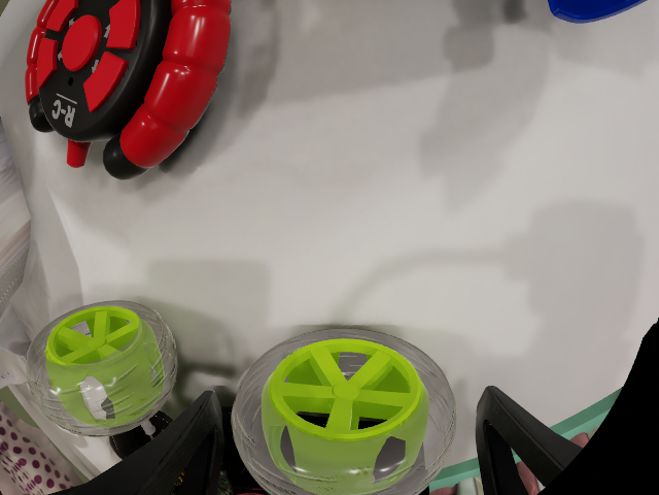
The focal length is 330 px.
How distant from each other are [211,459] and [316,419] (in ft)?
0.157

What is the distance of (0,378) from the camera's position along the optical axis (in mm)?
177

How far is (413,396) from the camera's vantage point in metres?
0.082

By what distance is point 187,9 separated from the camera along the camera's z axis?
7.0cm

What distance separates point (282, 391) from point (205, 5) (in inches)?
4.47

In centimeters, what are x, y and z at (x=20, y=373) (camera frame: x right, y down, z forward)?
(-28.5, 11.6, 18.9)

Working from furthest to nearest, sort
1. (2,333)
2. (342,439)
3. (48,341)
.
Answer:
(2,333) > (48,341) > (342,439)

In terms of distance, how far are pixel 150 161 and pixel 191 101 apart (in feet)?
0.081

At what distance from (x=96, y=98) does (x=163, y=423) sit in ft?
0.426

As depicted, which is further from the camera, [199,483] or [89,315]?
[89,315]

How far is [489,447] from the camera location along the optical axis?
92 millimetres

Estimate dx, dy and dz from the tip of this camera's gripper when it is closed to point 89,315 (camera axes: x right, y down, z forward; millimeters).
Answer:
(-115, -26, 14)

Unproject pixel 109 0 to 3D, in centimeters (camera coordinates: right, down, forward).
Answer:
(-7.2, -8.0, 6.8)

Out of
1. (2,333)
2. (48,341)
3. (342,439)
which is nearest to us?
(342,439)

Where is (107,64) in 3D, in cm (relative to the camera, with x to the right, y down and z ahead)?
(-6.8, -5.6, 7.3)

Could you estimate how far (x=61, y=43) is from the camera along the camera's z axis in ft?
0.243

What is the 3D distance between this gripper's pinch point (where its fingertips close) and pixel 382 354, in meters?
0.023

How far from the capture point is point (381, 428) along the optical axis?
7.2 cm

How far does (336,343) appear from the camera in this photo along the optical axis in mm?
109

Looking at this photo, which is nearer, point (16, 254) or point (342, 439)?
point (342, 439)

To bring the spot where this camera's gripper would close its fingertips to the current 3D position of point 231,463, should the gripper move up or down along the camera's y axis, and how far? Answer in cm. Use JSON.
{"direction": "down", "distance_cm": 2.3}

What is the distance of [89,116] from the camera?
3.21 inches

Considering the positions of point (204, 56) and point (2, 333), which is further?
point (2, 333)

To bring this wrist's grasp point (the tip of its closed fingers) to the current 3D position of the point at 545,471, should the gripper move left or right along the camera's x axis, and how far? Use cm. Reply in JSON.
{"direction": "right", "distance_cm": 4.9}

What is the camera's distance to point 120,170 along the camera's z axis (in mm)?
92

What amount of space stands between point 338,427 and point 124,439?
118 millimetres

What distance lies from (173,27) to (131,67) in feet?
0.057
